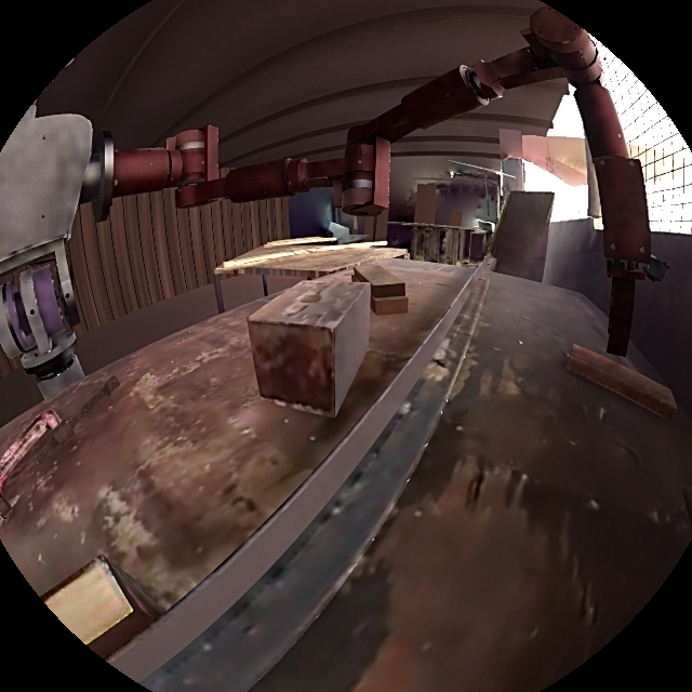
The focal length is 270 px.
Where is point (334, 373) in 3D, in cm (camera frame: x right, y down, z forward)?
(-0.7, 1.8, 17.8)

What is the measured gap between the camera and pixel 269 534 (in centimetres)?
9.0

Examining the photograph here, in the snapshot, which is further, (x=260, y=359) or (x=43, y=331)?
(x=43, y=331)

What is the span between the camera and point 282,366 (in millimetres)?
189

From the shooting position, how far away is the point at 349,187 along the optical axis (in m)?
0.371

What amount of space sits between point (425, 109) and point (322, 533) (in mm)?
427

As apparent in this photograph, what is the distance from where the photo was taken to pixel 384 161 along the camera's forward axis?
0.350 meters

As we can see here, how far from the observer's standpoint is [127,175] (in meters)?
0.299

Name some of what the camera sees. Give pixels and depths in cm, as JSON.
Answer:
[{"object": "long metal rail", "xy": [291, 584], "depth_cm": 8.6}, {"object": "wood offcut", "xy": [637, 389], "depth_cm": 16.2}, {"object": "brown wooden block", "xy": [308, 360], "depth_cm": 18.0}]

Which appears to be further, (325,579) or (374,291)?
(374,291)

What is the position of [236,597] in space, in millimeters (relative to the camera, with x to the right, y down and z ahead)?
(-47, 107, 74)

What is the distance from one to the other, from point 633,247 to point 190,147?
0.680 metres

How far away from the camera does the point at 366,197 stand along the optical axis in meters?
0.369

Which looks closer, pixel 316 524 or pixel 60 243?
pixel 316 524

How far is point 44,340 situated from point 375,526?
1.676 ft

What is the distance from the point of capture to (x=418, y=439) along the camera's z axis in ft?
0.555

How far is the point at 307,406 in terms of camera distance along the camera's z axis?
196mm

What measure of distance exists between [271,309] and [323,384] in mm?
68
